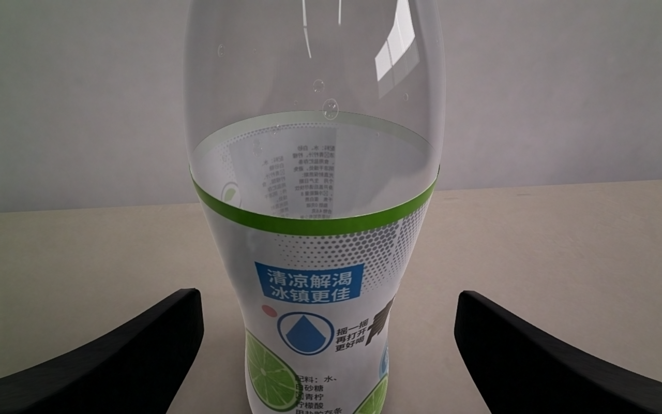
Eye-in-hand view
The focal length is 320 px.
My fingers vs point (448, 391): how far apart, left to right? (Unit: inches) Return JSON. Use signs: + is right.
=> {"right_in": 2.5}
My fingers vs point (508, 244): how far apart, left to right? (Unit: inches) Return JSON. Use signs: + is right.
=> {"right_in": 6.0}
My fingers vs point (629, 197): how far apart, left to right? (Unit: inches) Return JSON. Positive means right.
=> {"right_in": 12.4}
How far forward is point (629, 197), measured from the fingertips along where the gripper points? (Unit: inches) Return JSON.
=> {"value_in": 8.4}
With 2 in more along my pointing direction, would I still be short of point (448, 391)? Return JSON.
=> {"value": false}
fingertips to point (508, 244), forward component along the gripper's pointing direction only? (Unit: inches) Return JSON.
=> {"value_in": 5.6}
